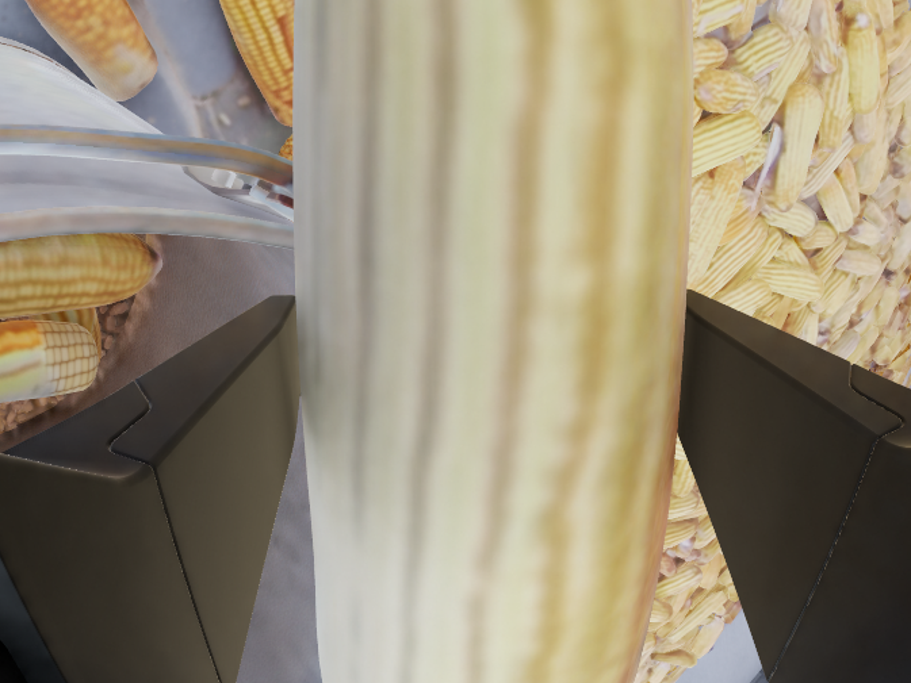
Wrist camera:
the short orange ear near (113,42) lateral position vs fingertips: left: 18.2 centimeters
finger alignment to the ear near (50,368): left: 20.9 centimeters; down: 15.7 centimeters
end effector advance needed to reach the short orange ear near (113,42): 31.9 centimeters
